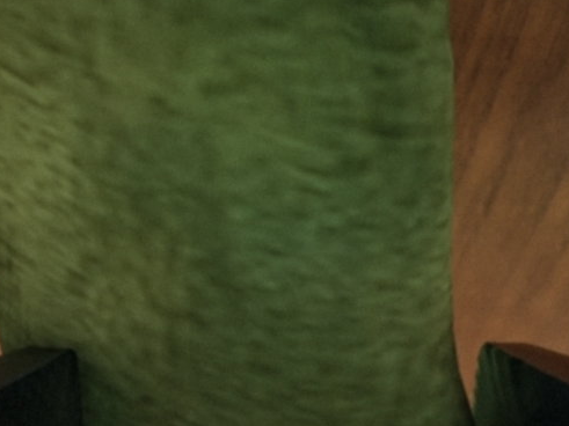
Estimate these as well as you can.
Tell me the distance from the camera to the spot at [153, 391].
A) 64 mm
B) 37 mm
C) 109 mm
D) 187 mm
A)
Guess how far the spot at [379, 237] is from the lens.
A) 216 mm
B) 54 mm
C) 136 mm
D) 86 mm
B)
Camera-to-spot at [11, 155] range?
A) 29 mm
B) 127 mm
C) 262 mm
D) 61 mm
D)
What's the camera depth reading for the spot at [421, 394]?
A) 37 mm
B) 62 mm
B)
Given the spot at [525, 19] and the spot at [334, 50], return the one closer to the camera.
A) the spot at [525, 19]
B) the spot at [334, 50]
B)
